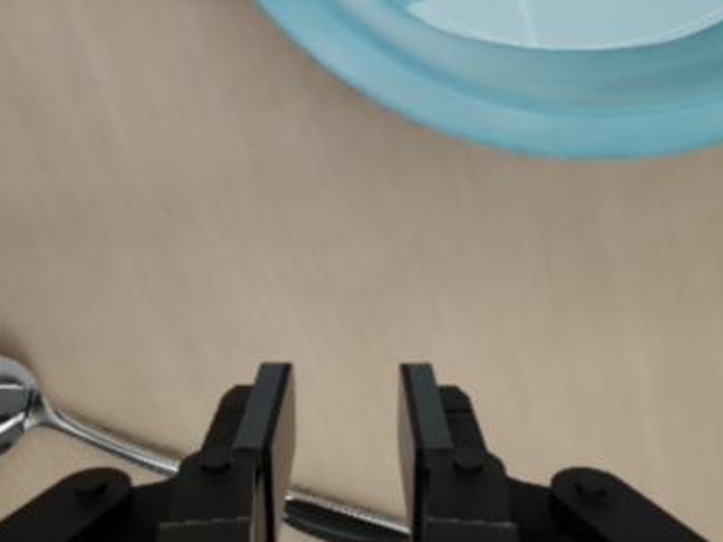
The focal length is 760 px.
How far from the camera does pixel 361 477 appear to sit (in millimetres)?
380

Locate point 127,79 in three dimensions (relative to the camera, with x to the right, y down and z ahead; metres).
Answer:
(-0.095, -0.078, 0.309)

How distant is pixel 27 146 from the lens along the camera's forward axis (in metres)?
0.320

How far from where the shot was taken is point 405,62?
0.703ft

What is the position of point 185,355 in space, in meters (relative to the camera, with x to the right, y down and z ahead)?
(-0.082, 0.039, 0.356)

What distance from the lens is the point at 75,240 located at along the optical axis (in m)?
0.336

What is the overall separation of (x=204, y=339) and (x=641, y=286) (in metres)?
0.199

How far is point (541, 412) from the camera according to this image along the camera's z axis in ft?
1.195

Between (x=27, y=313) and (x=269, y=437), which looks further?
(x=27, y=313)

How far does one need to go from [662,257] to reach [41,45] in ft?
0.899

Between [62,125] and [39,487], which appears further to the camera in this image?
[39,487]

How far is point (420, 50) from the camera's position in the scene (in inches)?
8.77

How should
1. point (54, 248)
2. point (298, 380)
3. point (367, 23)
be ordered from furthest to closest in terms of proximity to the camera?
point (298, 380), point (54, 248), point (367, 23)

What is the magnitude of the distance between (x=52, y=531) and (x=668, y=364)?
30.8 cm

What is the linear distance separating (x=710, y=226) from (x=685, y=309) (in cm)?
3.9

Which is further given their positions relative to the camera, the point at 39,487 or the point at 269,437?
the point at 39,487

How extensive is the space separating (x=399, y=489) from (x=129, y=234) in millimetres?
181

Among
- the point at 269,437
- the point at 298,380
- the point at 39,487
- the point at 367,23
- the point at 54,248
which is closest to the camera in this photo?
the point at 269,437

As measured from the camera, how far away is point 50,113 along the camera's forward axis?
1.034 feet

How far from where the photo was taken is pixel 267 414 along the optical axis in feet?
0.462

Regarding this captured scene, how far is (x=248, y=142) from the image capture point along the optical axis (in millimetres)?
318

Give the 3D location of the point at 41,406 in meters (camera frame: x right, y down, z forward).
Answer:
(-0.153, 0.065, 0.366)
